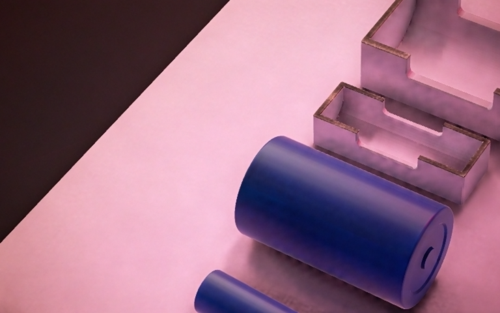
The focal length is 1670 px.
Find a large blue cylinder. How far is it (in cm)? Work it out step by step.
Location: (325, 222)
Opposite edges: (244, 175), (441, 264)
Span in the image = sqrt((441 - 244)**2 + (264 - 175)**2) = 216 px
True span ~ 6.5 cm
Depth = focal length * true span / span in the image = 1670 * 6.5 / 216 = 50.3 cm
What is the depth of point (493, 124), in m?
0.545
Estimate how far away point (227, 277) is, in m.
0.494
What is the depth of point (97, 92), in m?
0.580
